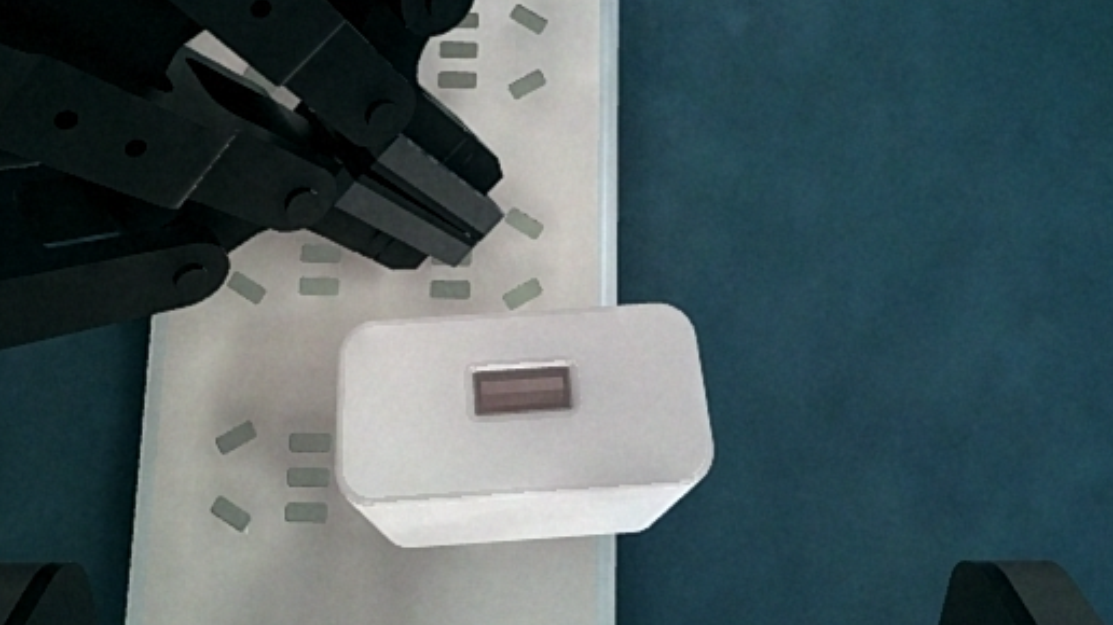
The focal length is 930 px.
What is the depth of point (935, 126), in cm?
21.8
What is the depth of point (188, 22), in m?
0.112
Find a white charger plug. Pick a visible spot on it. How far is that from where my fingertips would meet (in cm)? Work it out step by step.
Where the fingertips would meet: pixel (519, 618), depth: about 8.3 cm
White charger plug: pixel (497, 457), depth: about 12.2 cm
Ahead = object depth - fingertip depth = 12.2 - 8.3 = 3.9 cm
Right of the fingertips: about -0.3 cm
Down from the fingertips: about -0.3 cm
Straight-line distance = sqrt(ahead^2 + right^2 + down^2) = sqrt(3.9^2 + (-0.3)^2 + (-0.3)^2) = 3.9 cm
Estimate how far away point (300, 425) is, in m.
0.178
